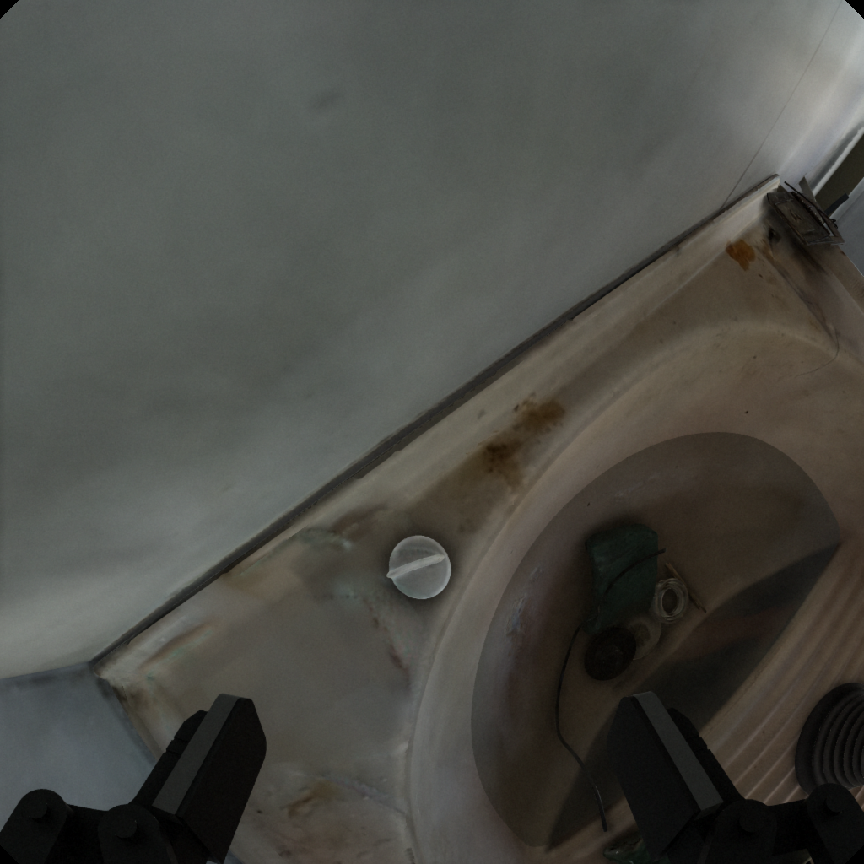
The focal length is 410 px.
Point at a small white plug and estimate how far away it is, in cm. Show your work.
Location: (422, 569)
Opposite edges: (397, 545), (442, 589)
Apparent size = √((442 - 397)² + (589 - 545)²) = 63 px
Actual size ≈ 2.5 cm
Depth = focal length × actual size / apparent size = 410 × 2.5 / 63 = 16.3 cm
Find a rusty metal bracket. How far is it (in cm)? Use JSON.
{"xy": [815, 235], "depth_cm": 19.7}
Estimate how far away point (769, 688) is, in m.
0.215
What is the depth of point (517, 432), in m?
0.180
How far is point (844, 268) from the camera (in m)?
0.202
